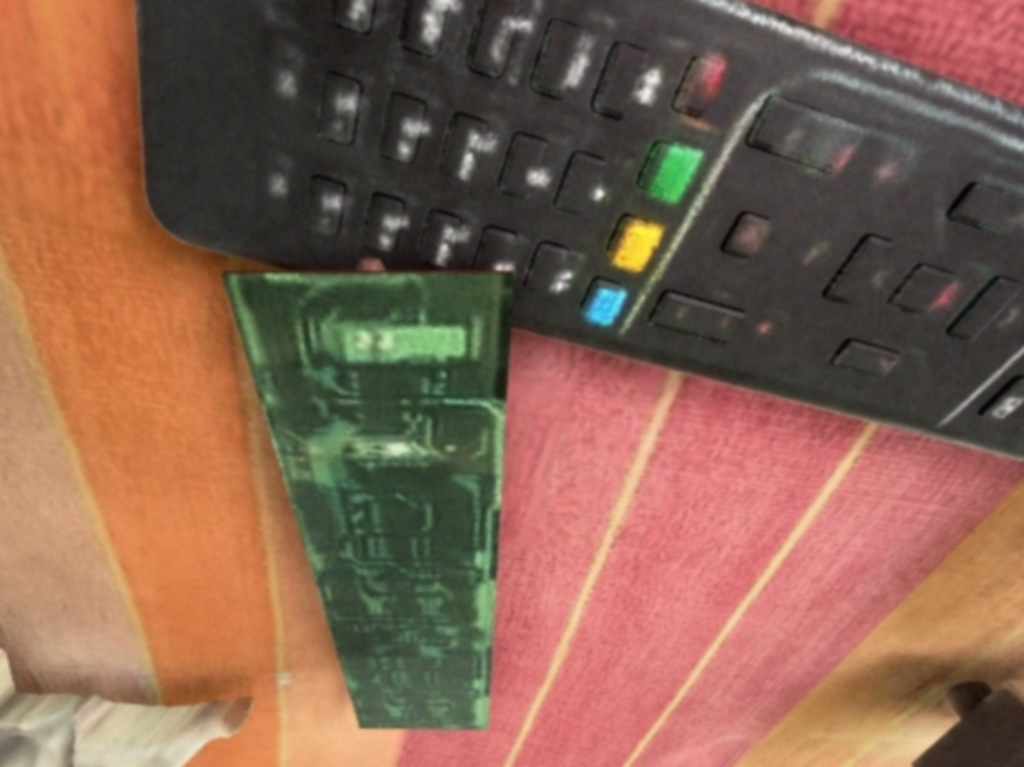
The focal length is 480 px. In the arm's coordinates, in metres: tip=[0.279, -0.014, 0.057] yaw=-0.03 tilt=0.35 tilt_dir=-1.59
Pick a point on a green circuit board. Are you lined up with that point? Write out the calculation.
Green circuit board: at (369, 355)
Going straight down, the gripper lands at: (436, 561)
Offset right in the image: about -0.009 m
Offset up in the image: about 0.052 m
Image right, in the arm's axes = (cos(yaw), sin(yaw)) = (cos(-0.03), sin(-0.03)) = (1.000, -0.030)
Image up, in the arm's axes = (-sin(yaw), cos(yaw)) = (0.030, 1.000)
Move = offset right * image right + offset up * image up = -0.009 * (1.000, -0.030) + 0.052 * (0.030, 1.000) = (-0.007, 0.052) m
Target = tip + move = (0.279, -0.014) + (-0.007, 0.052) = (0.272, 0.038) m
Distance to move = sqrt((-0.007)^2 + 0.052^2) = 0.052 m
Lined up (within 0.02 m)? 0.052 >= 0.02, so no
